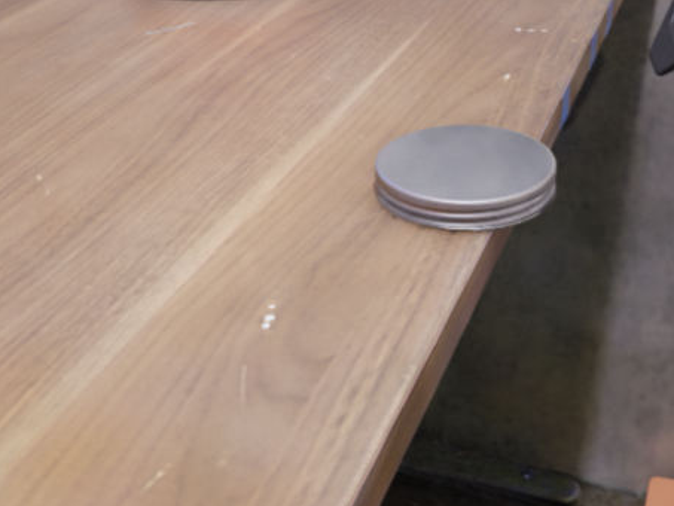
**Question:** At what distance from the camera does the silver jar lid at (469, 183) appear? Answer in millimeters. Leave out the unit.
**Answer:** 459

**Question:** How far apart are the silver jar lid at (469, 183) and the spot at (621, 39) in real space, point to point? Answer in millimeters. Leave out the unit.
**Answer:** 823

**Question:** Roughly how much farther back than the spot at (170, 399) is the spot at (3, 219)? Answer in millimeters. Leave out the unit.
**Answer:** 120

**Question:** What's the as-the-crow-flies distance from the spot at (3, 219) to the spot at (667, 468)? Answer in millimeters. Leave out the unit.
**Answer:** 1225

